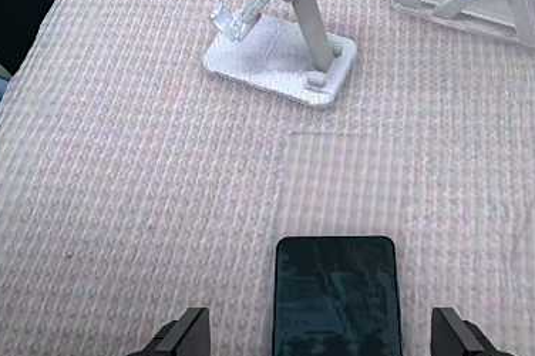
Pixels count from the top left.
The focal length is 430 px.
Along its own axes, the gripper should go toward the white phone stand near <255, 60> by 5.0 cm left and 13.2 cm up.
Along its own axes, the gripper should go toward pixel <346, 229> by 1.6 cm right and 1.5 cm up.
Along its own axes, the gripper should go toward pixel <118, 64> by 16.0 cm left and 13.1 cm up.
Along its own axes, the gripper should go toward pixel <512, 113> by 13.8 cm right and 9.1 cm up.
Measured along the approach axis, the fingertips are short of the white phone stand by 17.8 cm.
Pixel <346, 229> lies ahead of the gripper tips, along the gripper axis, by 11.2 cm.
